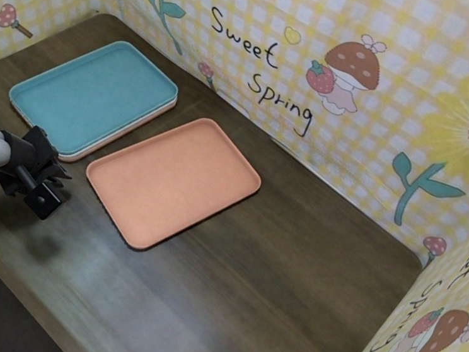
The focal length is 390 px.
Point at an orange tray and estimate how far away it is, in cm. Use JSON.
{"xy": [181, 158], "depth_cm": 82.2}
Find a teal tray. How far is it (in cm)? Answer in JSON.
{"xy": [98, 97], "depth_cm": 84.7}
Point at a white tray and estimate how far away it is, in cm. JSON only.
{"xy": [115, 132], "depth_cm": 80.3}
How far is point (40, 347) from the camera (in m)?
1.298
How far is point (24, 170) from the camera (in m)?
0.566
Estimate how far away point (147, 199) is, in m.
0.763
